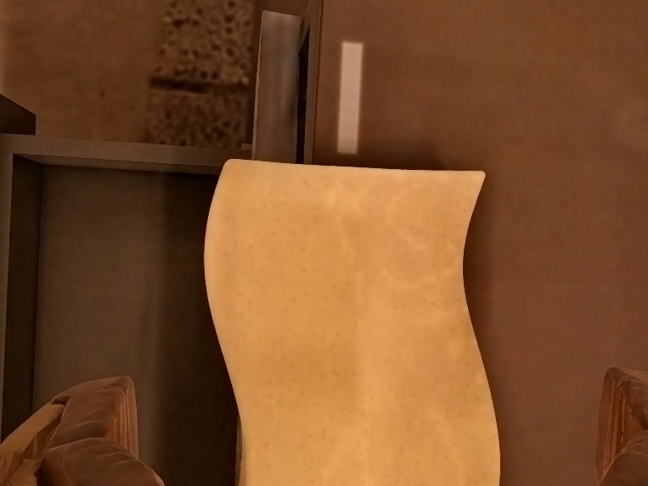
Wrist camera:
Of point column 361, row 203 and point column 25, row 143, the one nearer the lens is point column 361, row 203.
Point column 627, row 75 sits 208 millimeters from the camera.
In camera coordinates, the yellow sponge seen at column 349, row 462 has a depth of 167 millimeters.
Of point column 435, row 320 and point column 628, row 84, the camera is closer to point column 435, row 320.
